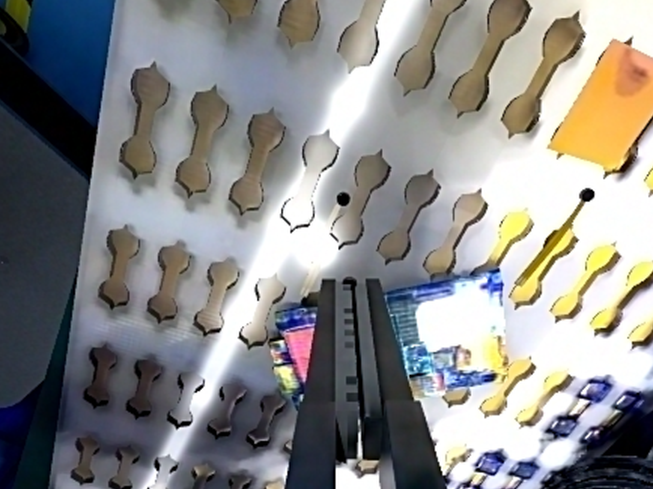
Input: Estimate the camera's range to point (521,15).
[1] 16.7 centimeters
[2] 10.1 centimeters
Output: 2
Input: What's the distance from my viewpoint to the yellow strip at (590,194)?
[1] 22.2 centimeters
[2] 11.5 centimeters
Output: 2
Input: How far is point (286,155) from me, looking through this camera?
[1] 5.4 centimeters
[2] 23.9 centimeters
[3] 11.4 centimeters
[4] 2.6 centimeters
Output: 3
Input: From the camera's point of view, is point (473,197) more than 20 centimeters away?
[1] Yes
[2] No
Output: 2
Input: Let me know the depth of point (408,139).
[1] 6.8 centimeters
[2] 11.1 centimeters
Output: 2
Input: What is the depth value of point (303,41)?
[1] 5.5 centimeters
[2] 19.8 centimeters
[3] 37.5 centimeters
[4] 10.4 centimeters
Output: 4
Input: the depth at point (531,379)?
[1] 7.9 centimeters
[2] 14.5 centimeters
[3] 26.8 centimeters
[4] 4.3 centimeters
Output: 2
